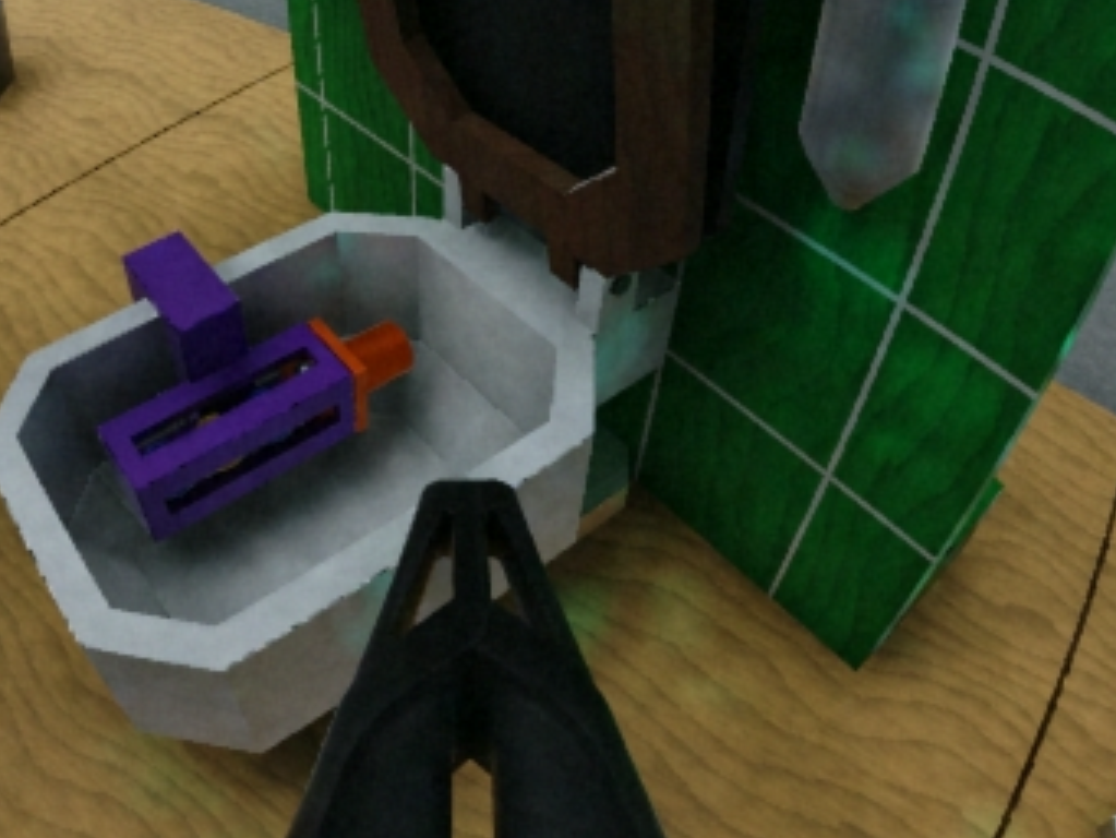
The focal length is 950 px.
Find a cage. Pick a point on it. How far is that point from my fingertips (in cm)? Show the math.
Where the fingertips would meet: pixel (475, 490), depth ≈ 9.6 cm
Cage: pixel (224, 387), depth ≈ 15.9 cm
Forward = object depth − fingertip depth = 15.9 − 9.6 = 6.3 cm
Right of the fingertips ≈ -4.0 cm
Down from the fingertips ≈ -0.8 cm
Straight-line distance = √(forward² + right² + down²) = √(6.3² + (-4.0)² + (-0.8)²) = 7.5 cm
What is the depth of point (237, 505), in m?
0.176
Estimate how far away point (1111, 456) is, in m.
0.200
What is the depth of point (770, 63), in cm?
12.4
